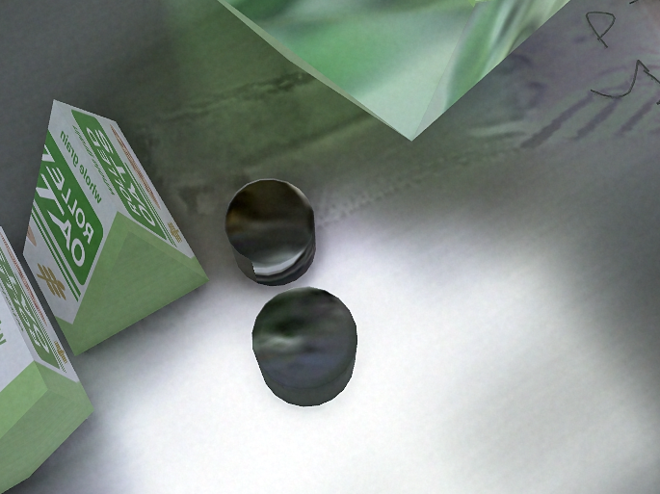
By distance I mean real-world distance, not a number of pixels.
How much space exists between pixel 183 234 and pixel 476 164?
0.150 metres

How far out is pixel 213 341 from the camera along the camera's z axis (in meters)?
0.382

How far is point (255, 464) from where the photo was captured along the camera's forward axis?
0.362 meters

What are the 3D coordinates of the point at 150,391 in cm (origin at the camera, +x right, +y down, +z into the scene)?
(-8.1, 6.5, 37.3)

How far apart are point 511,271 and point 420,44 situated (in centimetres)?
16.0

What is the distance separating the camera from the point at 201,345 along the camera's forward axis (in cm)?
38.1

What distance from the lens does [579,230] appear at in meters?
0.401

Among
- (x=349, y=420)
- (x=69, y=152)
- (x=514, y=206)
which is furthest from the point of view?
(x=514, y=206)

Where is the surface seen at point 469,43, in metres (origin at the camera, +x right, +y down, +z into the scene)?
(0.046, -0.067, 0.269)

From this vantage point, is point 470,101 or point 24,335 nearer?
point 24,335

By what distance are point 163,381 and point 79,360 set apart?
4.0cm

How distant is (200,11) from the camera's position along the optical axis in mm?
446

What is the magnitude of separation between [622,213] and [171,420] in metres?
0.237

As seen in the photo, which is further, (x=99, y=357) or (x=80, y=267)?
(x=99, y=357)

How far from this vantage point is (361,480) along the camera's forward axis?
360mm

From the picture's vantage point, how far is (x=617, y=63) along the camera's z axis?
435mm

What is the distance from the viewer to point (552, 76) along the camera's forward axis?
432 mm
